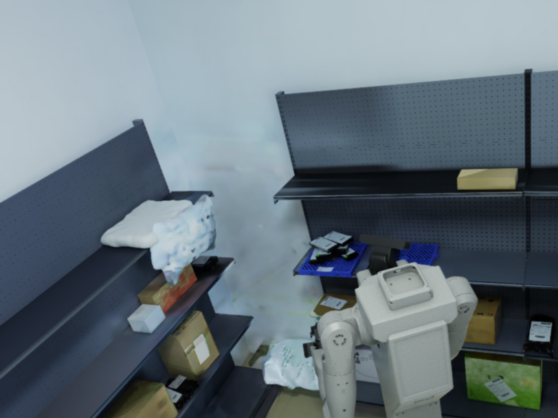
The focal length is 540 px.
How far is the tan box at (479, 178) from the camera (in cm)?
226.8
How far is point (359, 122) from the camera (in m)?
2.681
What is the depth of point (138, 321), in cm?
271.8
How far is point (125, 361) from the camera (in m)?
2.580
